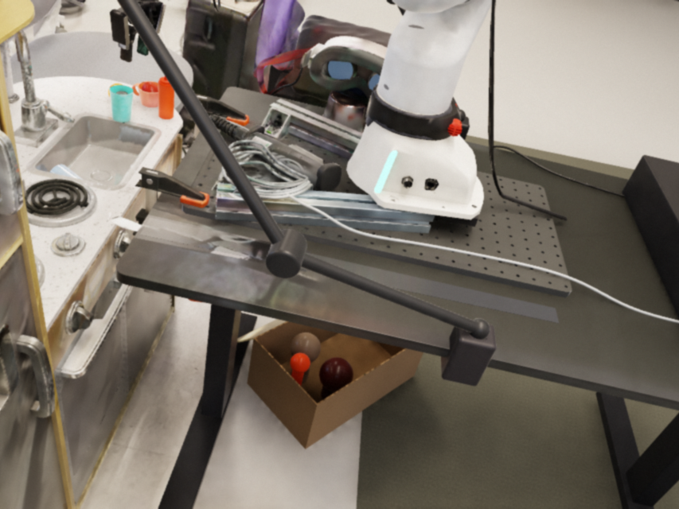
Estimate the camera's range to the faucet @ (26, 62). Report lengths in cm.
116.4 centimetres.
So how far away from us is the oven knob @ (78, 318) in this picture, in cm?
99.0 centimetres.
the teal cup @ (119, 106) further than 70 centimetres from cam
(Y/N)
Y.
Could you tell me how far apart the teal cup @ (119, 106) and the faucet @ (26, 62) really are, in cm?
20.4 centimetres.
Along the viewing direction, how far away is the coiled grey cable @ (301, 184), in cm?
95.0 centimetres.
